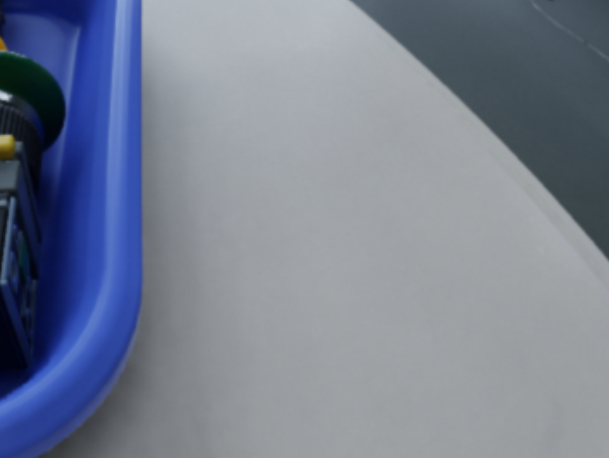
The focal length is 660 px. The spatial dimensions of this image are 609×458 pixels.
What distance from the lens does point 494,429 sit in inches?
6.42

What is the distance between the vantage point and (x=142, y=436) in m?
0.14

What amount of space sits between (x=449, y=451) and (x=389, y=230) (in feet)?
0.24

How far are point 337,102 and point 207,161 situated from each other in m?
0.06

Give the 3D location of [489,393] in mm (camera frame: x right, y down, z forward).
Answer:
(51, 43, 171)

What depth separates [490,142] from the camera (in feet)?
0.82

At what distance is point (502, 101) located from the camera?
5.884 feet

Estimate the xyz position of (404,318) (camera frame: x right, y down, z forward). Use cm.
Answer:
(2.8, 2.4, 18.0)

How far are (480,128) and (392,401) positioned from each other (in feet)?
0.44

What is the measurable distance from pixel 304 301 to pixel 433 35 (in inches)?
76.00

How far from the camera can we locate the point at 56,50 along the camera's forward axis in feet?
0.73

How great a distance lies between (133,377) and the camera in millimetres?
147

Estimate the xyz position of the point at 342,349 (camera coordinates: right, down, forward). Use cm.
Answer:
(1.0, 3.1, 16.8)

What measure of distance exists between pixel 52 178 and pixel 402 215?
10.7cm

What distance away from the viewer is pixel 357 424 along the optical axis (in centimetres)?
15.4

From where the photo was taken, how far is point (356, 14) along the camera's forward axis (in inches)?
11.72

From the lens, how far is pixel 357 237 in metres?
0.20

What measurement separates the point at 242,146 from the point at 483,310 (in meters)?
0.09
